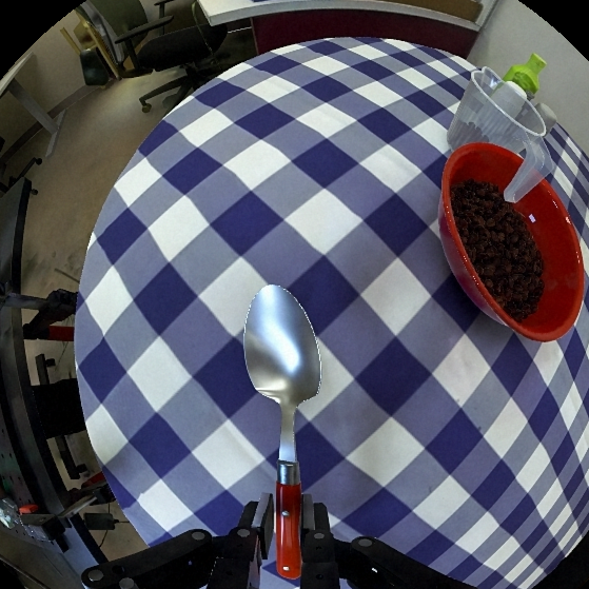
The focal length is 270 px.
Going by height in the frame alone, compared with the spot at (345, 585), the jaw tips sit higher.
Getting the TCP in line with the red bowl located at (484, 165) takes 0.164 meters right and 0.241 meters up.
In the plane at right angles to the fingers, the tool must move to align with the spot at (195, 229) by 0.076 meters left and 0.185 meters up.
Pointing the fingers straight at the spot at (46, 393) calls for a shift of 0.328 meters left and 0.023 meters up.
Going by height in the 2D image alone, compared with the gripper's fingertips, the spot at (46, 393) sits higher.
